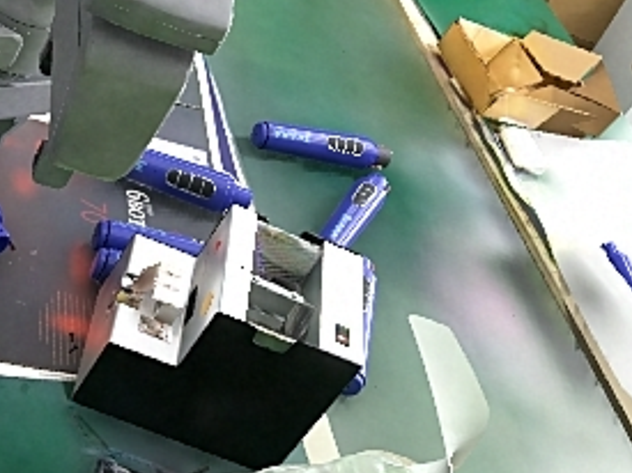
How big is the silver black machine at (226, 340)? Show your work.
Physical span ≈ 18.4 cm
Endpoints: (187, 445), (270, 225)
Apparent span = √((270 - 187)² + (445 - 225)²) = 235 px
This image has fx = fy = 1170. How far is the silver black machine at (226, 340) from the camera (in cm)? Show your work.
Depth = focal length · physical span / apparent span = 1170 · 18.4 / 235 = 91.6 cm
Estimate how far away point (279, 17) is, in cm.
158.6
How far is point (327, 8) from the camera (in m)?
1.687
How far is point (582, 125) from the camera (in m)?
1.749
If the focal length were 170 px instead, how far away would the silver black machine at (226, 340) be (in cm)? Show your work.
Depth = focal length · physical span / apparent span = 170 · 18.4 / 235 = 13.3 cm
